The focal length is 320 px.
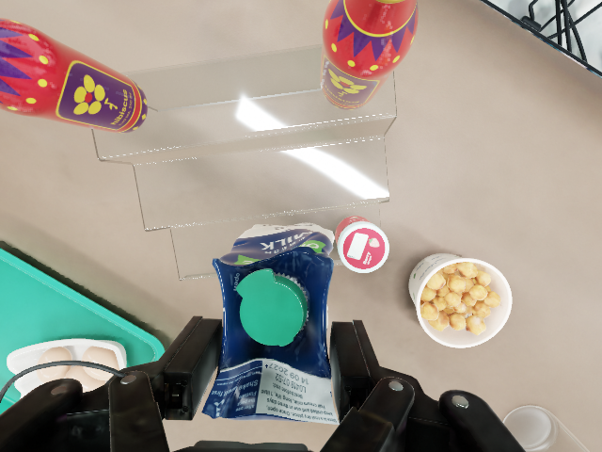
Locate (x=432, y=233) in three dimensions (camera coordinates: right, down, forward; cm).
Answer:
(18.5, 1.0, 45.9)

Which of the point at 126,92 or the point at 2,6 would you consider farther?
the point at 2,6

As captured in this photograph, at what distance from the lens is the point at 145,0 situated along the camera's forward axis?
16.75 inches

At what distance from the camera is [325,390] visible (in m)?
0.143

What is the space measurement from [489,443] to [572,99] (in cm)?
50.0

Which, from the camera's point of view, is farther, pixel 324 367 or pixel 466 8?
pixel 466 8

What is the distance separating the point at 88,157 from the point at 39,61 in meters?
0.321

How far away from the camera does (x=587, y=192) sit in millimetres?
441

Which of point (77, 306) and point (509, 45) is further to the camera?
point (77, 306)

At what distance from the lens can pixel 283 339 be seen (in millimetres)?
149

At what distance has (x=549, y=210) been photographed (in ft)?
1.467

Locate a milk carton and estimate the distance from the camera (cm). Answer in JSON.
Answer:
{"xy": [252, 374], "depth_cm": 15.5}

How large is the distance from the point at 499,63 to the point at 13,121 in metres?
0.664

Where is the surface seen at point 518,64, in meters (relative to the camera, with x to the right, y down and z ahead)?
(0.277, -0.206, 0.414)

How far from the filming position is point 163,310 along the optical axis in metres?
0.494

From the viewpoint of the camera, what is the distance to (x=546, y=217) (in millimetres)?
449

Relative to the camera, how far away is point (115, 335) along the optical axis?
1.637ft

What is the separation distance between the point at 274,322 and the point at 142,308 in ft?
1.387
